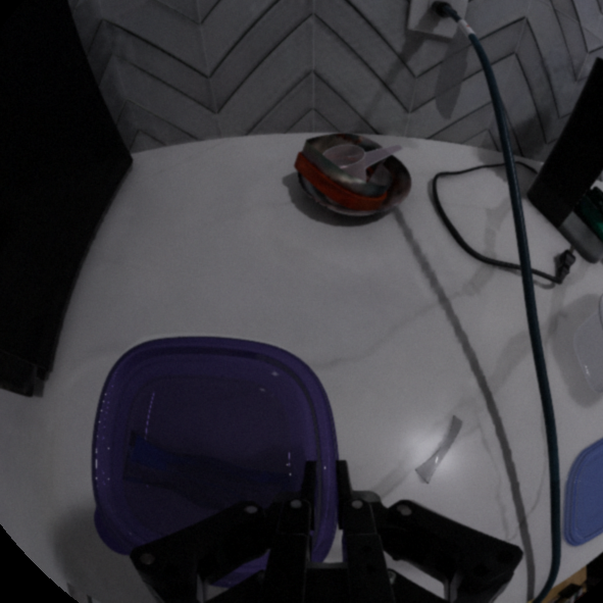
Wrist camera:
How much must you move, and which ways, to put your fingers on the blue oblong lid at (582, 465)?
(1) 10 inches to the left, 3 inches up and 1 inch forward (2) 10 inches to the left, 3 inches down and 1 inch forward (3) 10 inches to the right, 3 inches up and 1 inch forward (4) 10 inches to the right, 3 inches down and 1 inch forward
4
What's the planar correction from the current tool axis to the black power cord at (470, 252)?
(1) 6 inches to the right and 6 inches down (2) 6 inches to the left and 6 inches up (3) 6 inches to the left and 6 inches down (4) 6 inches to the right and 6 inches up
4
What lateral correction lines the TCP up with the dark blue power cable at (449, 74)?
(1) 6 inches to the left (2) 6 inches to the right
2
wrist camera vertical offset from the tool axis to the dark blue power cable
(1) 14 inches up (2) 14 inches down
1
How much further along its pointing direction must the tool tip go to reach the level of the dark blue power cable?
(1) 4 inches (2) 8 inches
1
